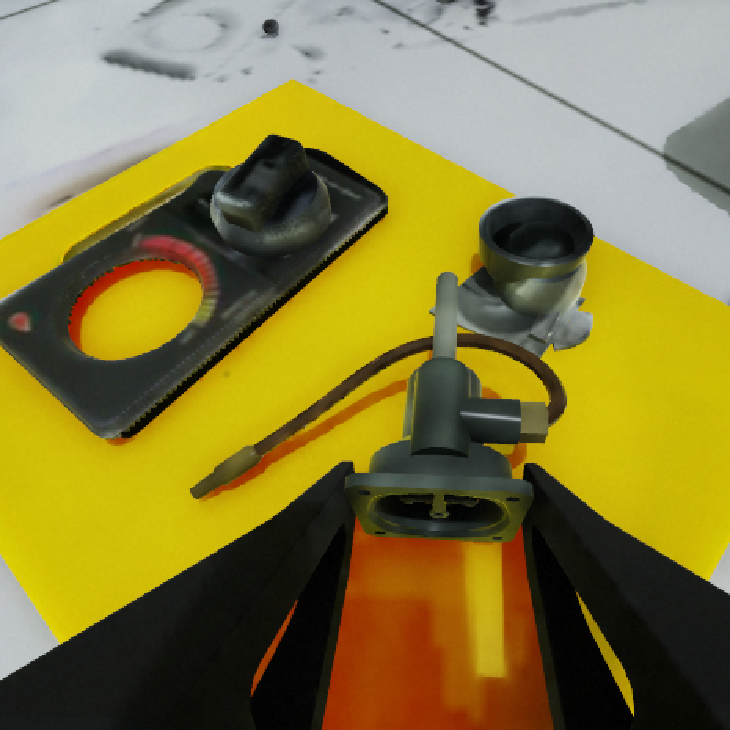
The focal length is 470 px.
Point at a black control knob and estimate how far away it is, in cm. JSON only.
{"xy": [273, 225], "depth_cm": 15.6}
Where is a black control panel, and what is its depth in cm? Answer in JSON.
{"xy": [110, 404], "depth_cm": 13.7}
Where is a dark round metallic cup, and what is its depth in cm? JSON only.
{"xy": [532, 266], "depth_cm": 14.9}
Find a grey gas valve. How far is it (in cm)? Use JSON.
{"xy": [479, 482], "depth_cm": 9.3}
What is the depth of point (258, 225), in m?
0.155
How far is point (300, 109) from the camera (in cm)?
22.4
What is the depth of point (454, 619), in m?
0.120
